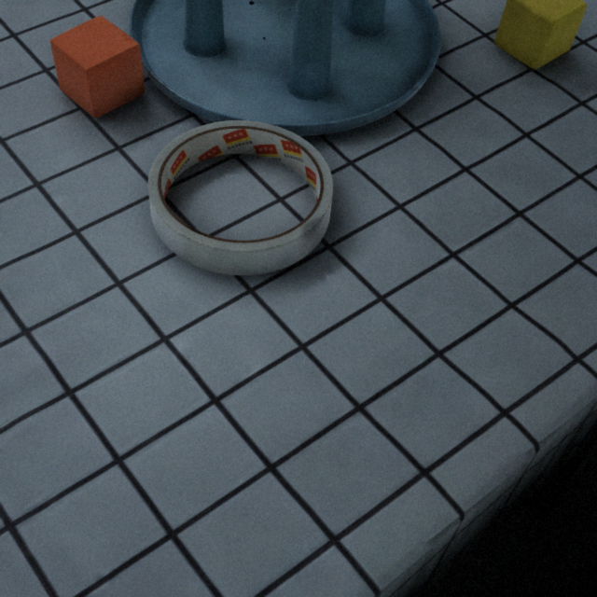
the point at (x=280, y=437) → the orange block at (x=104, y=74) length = 218 mm
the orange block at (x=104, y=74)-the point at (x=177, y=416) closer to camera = the point at (x=177, y=416)
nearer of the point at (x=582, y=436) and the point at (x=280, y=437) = the point at (x=280, y=437)
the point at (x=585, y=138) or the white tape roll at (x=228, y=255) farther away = the point at (x=585, y=138)
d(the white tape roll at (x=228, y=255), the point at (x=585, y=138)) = 221 mm
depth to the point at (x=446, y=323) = 408 mm
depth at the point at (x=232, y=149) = 466 mm
